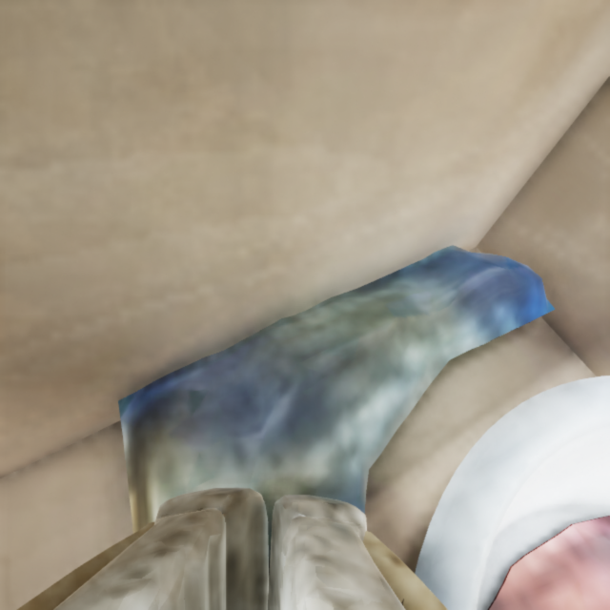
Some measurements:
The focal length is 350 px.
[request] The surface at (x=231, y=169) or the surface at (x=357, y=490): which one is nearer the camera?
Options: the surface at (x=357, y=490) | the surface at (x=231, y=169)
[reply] the surface at (x=231, y=169)
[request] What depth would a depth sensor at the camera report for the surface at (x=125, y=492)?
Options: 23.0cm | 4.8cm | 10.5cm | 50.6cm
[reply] 10.5cm
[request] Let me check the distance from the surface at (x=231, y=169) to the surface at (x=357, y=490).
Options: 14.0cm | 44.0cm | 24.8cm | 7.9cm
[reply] 7.9cm
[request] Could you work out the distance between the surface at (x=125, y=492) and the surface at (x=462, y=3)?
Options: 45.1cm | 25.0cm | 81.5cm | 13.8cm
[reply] 13.8cm
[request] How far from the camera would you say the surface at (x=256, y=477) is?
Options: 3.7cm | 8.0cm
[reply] 8.0cm
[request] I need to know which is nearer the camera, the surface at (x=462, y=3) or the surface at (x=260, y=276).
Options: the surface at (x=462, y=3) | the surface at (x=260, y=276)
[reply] the surface at (x=462, y=3)
